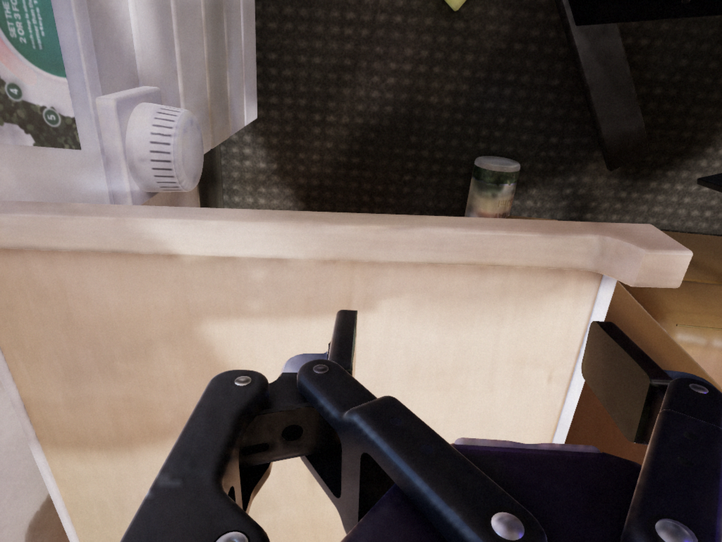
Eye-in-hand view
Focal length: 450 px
Say whether the spot at (108, 77) is located less than 20 cm from the camera that shot this. no
camera to the spray bottle at pixel (496, 178) distance pls 83.6 cm
Measure the spot at (407, 275) to the spray bottle at pixel (496, 178), straight line. 66.2 cm
Give me the range from the camera to the spot at (125, 400). 28.3 cm
Work out how far the spot at (407, 275) is from the camera's viewpoint. 23.8 cm
Check if the spot at (622, 297) is closer to camera than the spot at (370, 317). no
Find the depth of the spot at (493, 502). 7.1 cm
Give the depth of the spot at (417, 408) relative to the camera. 28.0 cm
